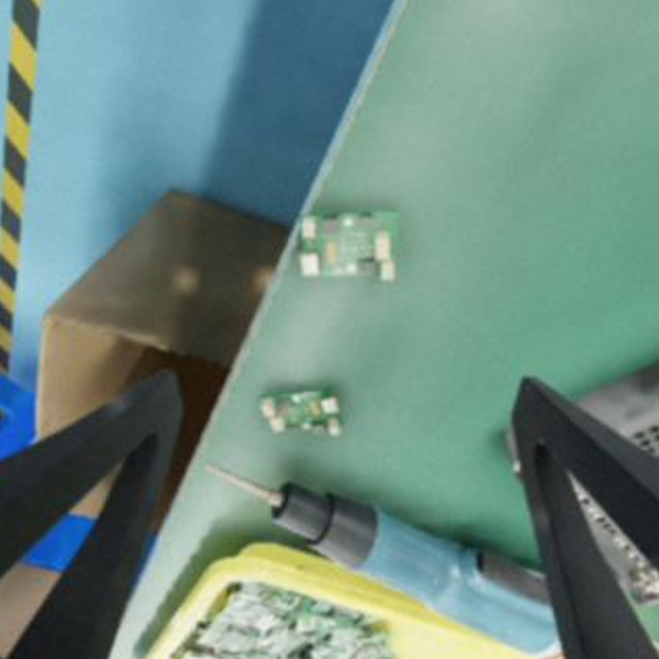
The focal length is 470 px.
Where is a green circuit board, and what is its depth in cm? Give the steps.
Position in the image: (324, 251)
Edges: (303, 244), (397, 244)
Apparent span = 397 − 303 = 94 px
True span ≈ 3.1 cm
Depth = focal length × true span / apparent span = 470 × 3.1 / 94 = 15.5 cm
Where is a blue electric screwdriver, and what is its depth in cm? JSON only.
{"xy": [405, 562], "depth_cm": 22.0}
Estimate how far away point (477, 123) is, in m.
0.136
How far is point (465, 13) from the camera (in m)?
0.121
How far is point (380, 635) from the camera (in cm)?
29.7
